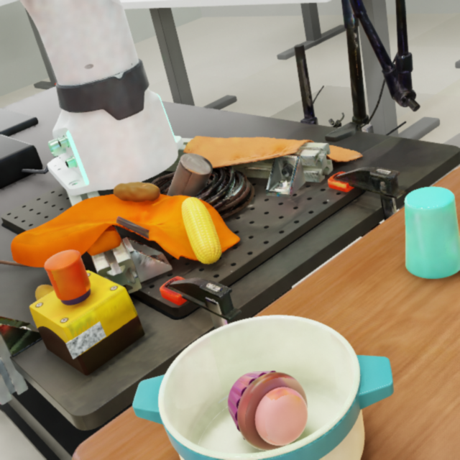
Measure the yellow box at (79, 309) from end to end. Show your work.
Real size: about 11.3 cm
Endpoints: (45, 261), (113, 357)
Size in pixels = sqrt((113 - 45)^2 + (357 - 261)^2) = 118 px
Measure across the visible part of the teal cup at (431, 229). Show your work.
Real size: about 7.7 cm
Endpoints: (431, 186), (433, 278)
Size in pixels = sqrt((433 - 431)^2 + (278 - 186)^2) = 92 px
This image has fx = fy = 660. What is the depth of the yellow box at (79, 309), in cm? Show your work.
Distance from the camera = focal length * real size / size in pixels = 660 * 11.3 / 118 = 63.2 cm
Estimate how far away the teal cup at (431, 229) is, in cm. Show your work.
Distance from the camera = focal length * real size / size in pixels = 660 * 7.7 / 92 = 55.2 cm
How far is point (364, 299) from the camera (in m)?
0.549
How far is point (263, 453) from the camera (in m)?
0.348
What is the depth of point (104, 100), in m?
0.825
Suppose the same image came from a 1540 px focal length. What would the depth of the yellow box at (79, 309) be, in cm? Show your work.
Distance from the camera = focal length * real size / size in pixels = 1540 * 11.3 / 118 = 147.5 cm
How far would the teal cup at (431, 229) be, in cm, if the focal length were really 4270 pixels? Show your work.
Distance from the camera = focal length * real size / size in pixels = 4270 * 7.7 / 92 = 357.4 cm
